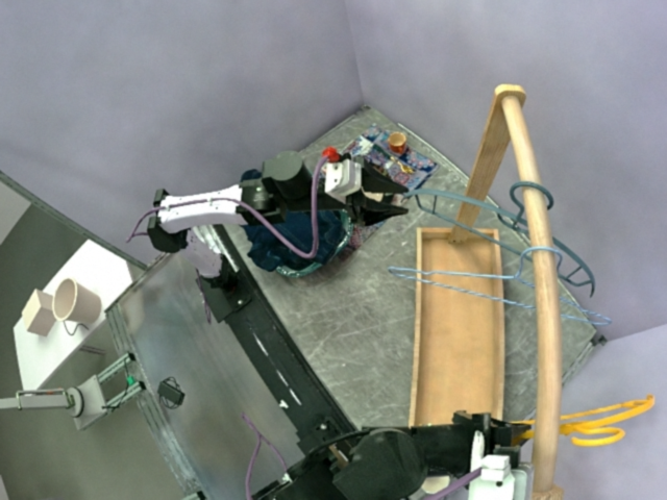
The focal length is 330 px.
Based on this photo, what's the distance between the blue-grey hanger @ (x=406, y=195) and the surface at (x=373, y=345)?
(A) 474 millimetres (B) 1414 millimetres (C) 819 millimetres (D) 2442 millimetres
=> A
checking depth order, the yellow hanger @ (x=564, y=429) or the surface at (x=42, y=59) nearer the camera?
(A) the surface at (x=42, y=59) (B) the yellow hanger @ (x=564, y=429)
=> B
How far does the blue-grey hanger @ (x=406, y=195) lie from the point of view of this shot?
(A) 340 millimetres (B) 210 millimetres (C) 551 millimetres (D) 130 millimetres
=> C
